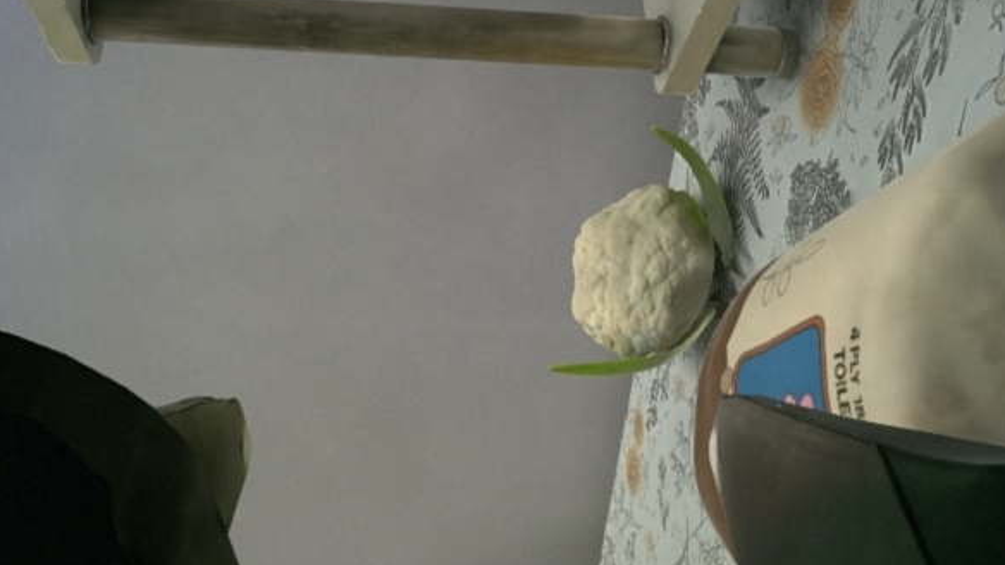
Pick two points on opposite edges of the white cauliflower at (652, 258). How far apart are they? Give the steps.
True size: about 8.9 cm
Endpoints: (575, 242), (712, 272)
Size in pixels = sqrt((712 - 575)^2 + (272 - 242)^2) = 140 px
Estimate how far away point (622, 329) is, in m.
0.51
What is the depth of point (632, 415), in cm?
72.2
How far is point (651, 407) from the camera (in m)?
0.67
